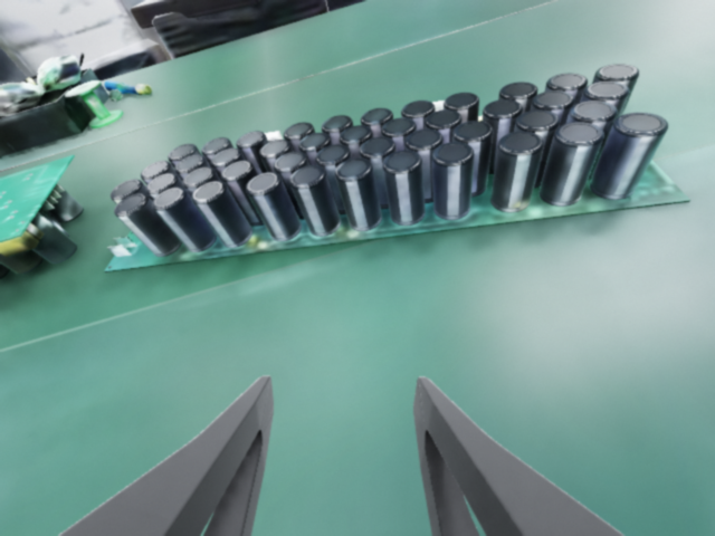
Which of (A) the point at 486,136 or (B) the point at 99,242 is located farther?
(B) the point at 99,242

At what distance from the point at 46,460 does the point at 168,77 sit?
882 millimetres

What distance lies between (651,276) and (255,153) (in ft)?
1.260

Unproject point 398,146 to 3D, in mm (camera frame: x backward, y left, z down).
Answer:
(-333, -40, -120)

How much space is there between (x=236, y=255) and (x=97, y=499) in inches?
8.66

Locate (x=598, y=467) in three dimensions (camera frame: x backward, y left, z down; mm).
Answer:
(-187, -135, 112)

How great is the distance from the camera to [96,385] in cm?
28.9

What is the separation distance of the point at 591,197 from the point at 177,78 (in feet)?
3.003

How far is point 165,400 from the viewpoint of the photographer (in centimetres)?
26.7

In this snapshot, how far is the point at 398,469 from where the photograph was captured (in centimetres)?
20.6

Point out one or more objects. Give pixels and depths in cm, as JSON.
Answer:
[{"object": "spool", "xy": [91, 101], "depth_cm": 68.3}, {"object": "circuit board", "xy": [523, 169], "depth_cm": 27.9}]

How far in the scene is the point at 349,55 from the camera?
2.236ft

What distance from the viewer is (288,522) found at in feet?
0.655

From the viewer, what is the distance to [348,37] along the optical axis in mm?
756

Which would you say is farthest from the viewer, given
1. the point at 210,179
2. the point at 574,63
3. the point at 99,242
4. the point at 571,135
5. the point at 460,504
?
the point at 574,63

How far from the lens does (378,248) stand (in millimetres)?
326

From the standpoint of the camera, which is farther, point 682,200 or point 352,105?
point 352,105

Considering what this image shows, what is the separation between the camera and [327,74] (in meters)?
0.639
